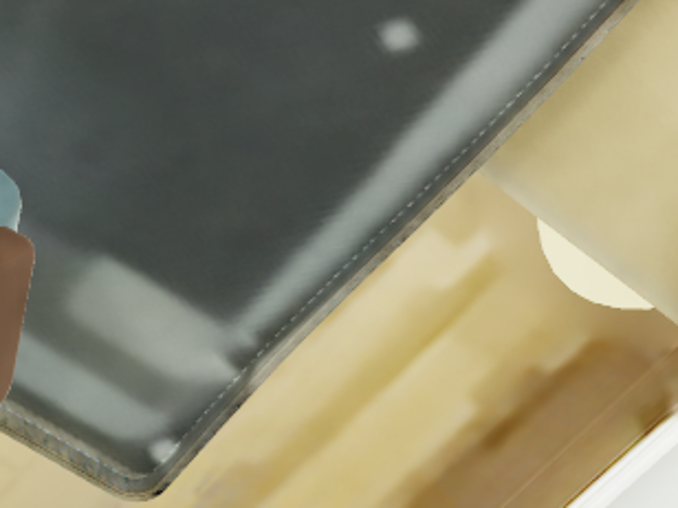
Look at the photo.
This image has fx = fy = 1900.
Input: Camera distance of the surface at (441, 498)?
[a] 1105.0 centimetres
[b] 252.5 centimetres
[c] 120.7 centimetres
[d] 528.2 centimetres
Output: [c]
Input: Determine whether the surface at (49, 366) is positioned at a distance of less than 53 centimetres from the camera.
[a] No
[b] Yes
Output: [b]
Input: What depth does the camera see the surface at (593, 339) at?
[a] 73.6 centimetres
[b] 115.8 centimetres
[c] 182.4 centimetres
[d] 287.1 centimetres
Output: [b]
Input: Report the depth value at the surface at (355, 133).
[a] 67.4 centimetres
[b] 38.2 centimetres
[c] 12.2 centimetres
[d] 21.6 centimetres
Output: [d]
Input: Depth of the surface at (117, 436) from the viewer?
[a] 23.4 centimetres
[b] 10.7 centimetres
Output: [a]
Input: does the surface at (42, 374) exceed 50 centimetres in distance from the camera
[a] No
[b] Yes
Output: [a]
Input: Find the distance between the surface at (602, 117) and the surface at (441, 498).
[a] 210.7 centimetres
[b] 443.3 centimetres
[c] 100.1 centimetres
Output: [c]
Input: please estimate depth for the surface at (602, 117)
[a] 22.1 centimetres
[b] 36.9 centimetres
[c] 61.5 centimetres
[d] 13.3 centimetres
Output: [a]
